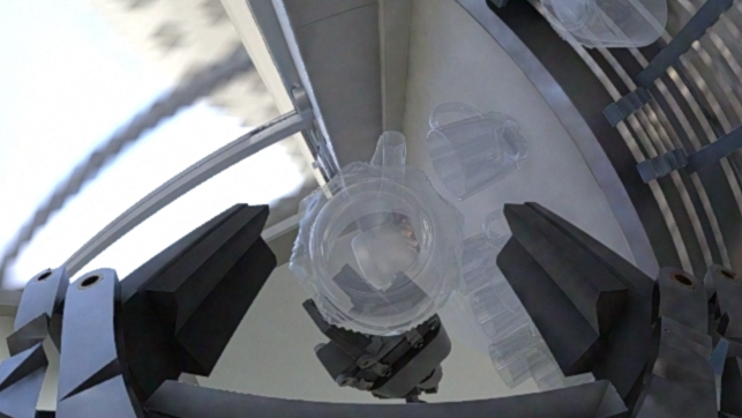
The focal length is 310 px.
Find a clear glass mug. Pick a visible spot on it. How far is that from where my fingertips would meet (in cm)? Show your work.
Where the fingertips would meet: pixel (386, 220), depth ≈ 11.1 cm
Clear glass mug: pixel (399, 269), depth ≈ 10.2 cm
Forward = object depth − fingertip depth = 10.2 − 11.1 = -0.9 cm
Right of the fingertips ≈ 0.4 cm
Down from the fingertips ≈ 1.7 cm
Distance = √(forward² + right² + down²) = √((-0.9)² + 0.4² + 1.7²) = 2.0 cm
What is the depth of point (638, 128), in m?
0.163
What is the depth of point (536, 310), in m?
0.071
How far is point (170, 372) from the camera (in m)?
0.052
